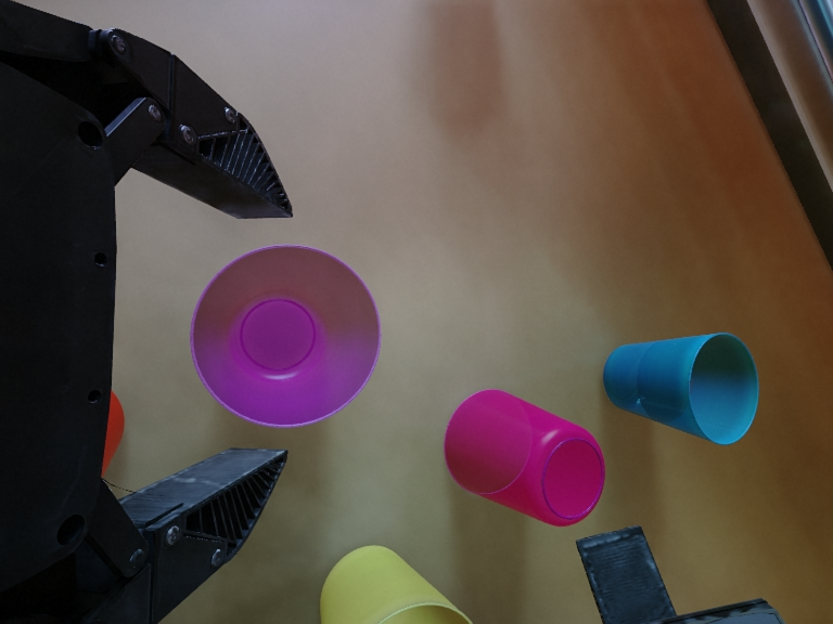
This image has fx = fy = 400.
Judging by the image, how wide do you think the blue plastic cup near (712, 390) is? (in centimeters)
About 7cm across.

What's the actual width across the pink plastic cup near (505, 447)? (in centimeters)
Roughly 6cm.

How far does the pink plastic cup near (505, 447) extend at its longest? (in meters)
About 0.10m.

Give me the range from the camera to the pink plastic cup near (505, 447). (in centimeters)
Estimated at 24cm.

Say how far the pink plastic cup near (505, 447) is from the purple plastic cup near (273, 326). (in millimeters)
Best guess: 158mm.

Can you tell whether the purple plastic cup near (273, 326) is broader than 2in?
Yep.

